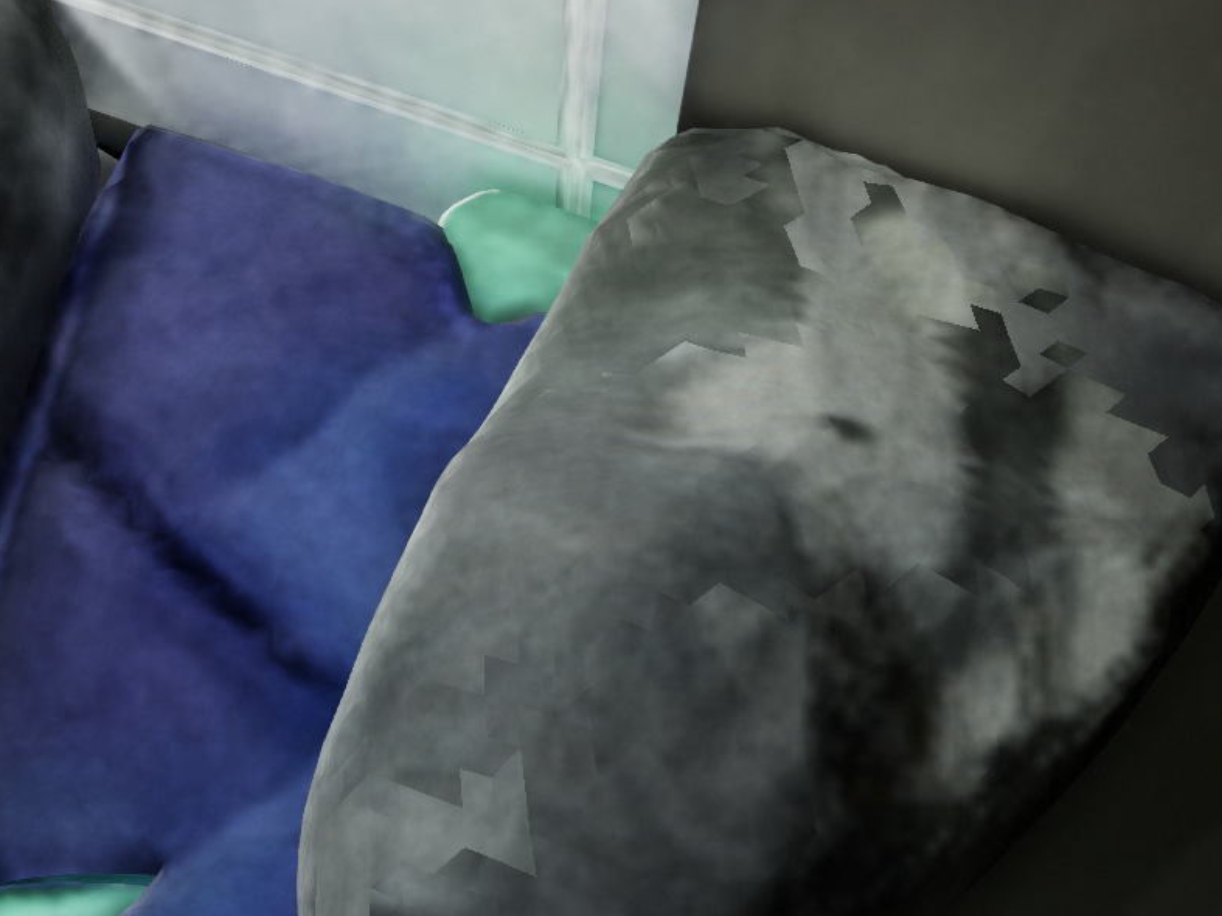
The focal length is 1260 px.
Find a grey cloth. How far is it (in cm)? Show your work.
Position in the image: (963, 517)
Edges: (433, 489), (1010, 846)
Span in pixels = √((1010 - 433)² + (846 - 489)²) = 679 px
Actual span ≈ 10.8 cm
Distance = focal length · actual span / span in pixels = 1260 · 10.8 / 679 = 20.0 cm
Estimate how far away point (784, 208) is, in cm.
24.2
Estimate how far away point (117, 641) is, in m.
0.28
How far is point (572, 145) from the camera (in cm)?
32.1
